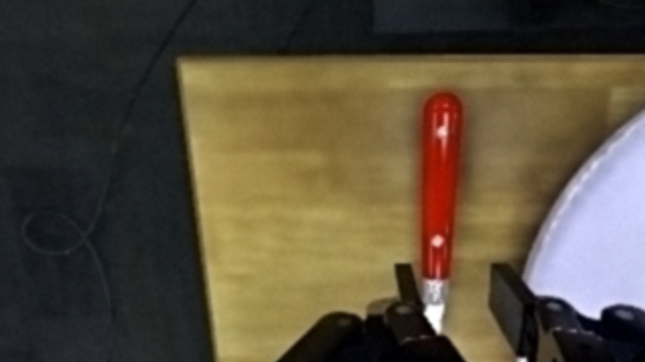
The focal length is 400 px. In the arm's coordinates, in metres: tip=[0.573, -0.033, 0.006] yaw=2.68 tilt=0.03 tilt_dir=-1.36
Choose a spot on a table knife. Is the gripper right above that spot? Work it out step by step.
Table knife: at (439, 163)
Where the gripper would land: (441, 265)
Offset right in the image ≈ -0.003 m
Offset up in the image ≈ 0.049 m
Image right, in the arm's axes = (cos(yaw), sin(yaw)) = (cos(2.68), sin(2.68)) = (-0.895, 0.445)
Image up, in the arm's axes = (-sin(yaw), cos(yaw)) = (-0.445, -0.895)
Move = offset right × image right + offset up × image up = -0.003 × (-0.895, 0.445) + 0.049 × (-0.445, -0.895) = (-0.019, -0.045) m
Goal = tip + move = (0.573, -0.033) + (-0.019, -0.045) = (0.554, -0.078) m
Distance to move = √((-0.019)² + (-0.045)²) = 0.049 m
Lined up (within 0.02 m)? 0.049 ≥ 0.02, so no
